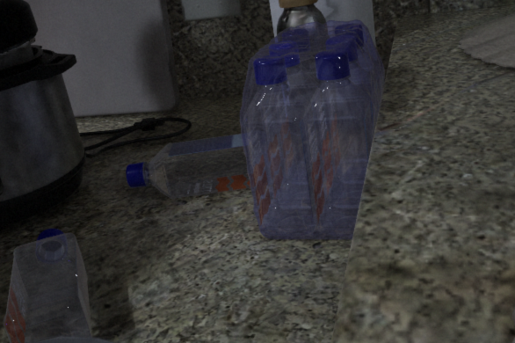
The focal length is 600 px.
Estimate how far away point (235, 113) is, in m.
1.062
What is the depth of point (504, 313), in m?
0.295
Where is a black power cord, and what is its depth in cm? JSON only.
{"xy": [146, 124], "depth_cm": 102.8}
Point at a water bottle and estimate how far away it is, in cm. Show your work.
Pixel: (191, 166)
Edge pixels: (191, 140), (198, 195)
Size in the image = sqrt((198 - 191)**2 + (195 - 140)**2) = 55 px
Actual size ~ 7.3 cm
Distance = focal length * actual size / size in the image = 600 * 7.3 / 55 = 79.6 cm
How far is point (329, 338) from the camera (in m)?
0.473
